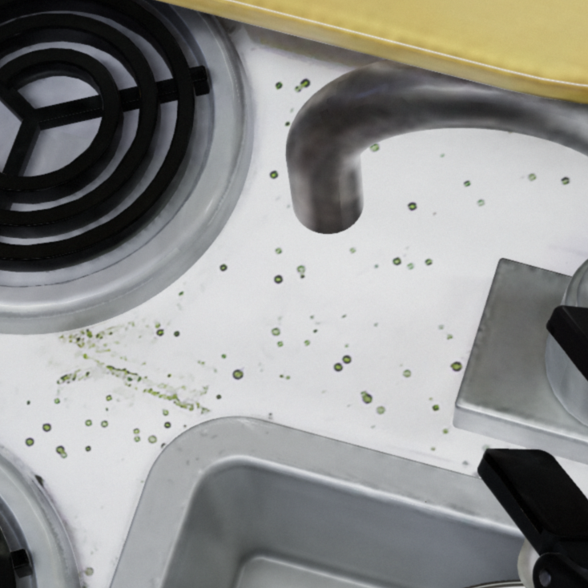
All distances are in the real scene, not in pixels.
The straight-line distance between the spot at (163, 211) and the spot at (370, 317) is 7.3 cm.
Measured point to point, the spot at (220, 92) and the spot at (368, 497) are 13.8 cm apart.
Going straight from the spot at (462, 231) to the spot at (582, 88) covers 25.6 cm.
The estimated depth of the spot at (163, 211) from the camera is 90.6 cm.
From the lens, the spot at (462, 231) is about 90.4 cm away.
